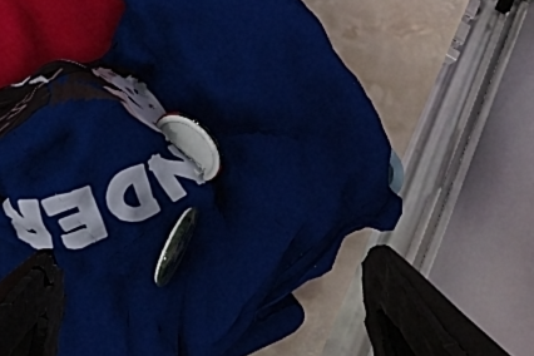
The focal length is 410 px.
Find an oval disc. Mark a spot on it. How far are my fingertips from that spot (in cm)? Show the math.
Where the fingertips would meet: pixel (212, 263), depth: about 10.0 cm
Oval disc: pixel (179, 125), depth: about 21.4 cm
Forward = object depth - fingertip depth = 21.4 - 10.0 = 11.4 cm
Right of the fingertips: about -2.0 cm
Down from the fingertips: about -4.2 cm
Total distance = sqrt(forward^2 + right^2 + down^2) = sqrt(11.4^2 + (-2.0)^2 + (-4.2)^2) = 12.3 cm
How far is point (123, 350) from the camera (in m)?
0.20
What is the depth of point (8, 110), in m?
0.20
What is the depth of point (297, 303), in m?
0.25
